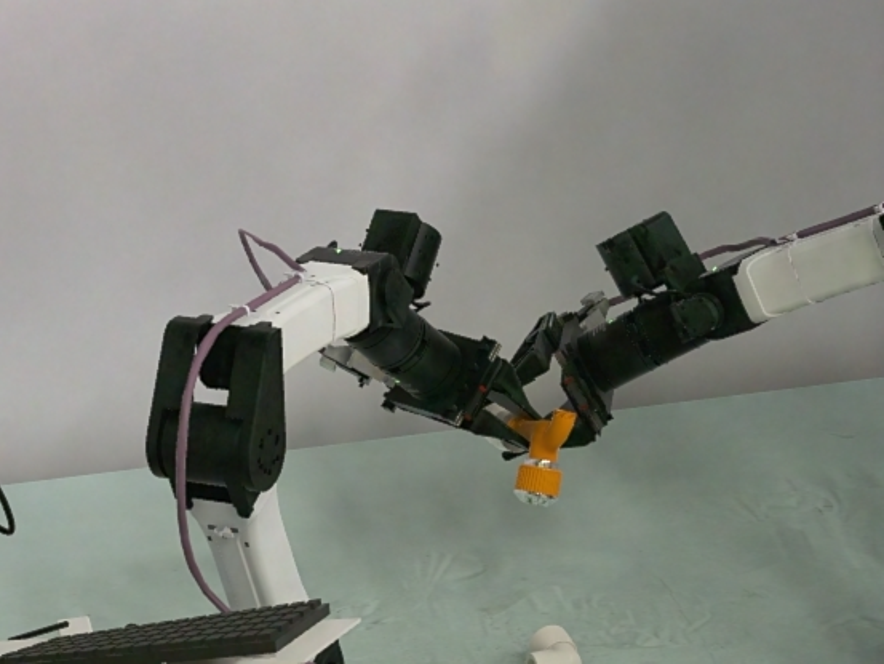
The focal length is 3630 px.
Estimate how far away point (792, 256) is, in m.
3.059
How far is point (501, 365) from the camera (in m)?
3.106
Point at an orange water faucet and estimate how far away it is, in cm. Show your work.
Pixel: (539, 464)
Endpoints: (524, 502), (541, 420)
Size in the image = √((541 − 524)² + (502 − 420)²) = 84 px
Actual size ≈ 7.1 cm
Depth = focal length × actual size ÷ size in the image = 3630 × 7.1 ÷ 84 = 306.8 cm
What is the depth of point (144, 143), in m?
3.630
